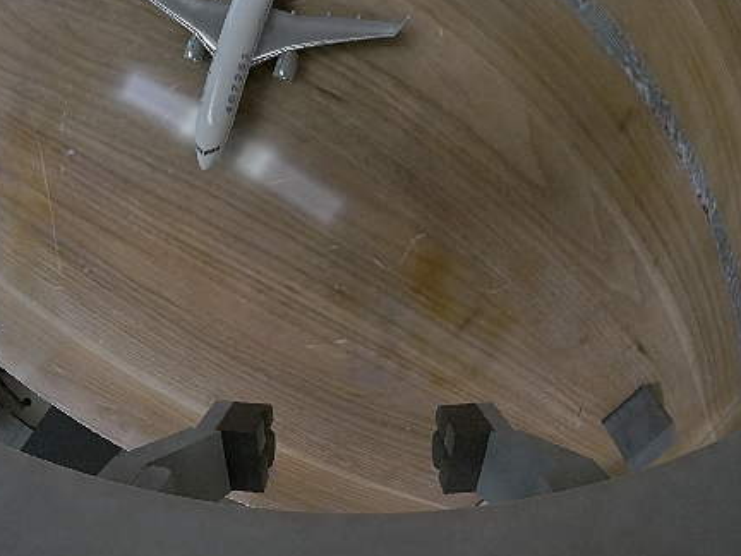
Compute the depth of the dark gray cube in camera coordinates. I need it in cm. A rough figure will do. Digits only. 23
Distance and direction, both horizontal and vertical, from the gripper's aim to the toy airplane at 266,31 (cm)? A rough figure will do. 4 left and 14 up
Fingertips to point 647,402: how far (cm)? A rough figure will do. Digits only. 30
